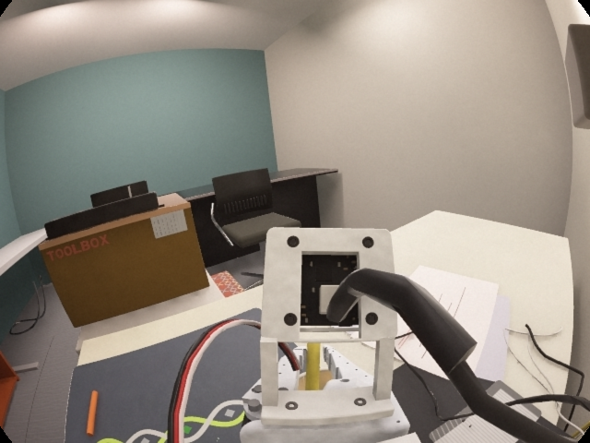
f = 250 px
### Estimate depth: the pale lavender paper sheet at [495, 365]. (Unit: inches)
Roughly 8.5 inches.

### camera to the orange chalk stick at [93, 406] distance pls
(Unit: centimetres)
Approximately 19.1 centimetres.

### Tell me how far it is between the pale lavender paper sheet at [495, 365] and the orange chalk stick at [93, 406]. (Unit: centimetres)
It comes to 55.7 centimetres.

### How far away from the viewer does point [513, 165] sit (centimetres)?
It's 115.0 centimetres away.

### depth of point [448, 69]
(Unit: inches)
Point [448, 69] sits about 51.8 inches away.

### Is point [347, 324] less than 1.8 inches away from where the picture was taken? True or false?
False

